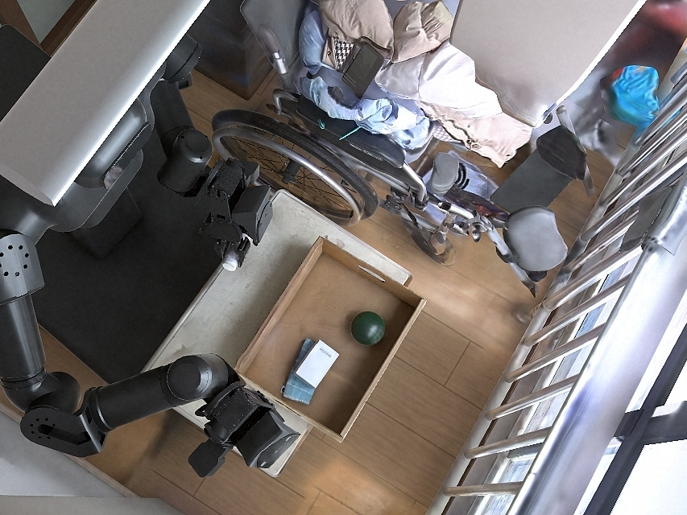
Measured point to point, the wheelchair at x=527, y=253 and the phone at x=367, y=70 are 2 feet apart.
Measured point to point, pixel x=26, y=398 and the blue jacket at x=394, y=117 are 3 feet apart.
Measured point to point, pixel x=298, y=398 and the beige puffy jacket at x=434, y=18 are 3 feet apart.
Measured point to point, the small white carton at x=325, y=358 and pixel x=418, y=243 are 2 feet apart.
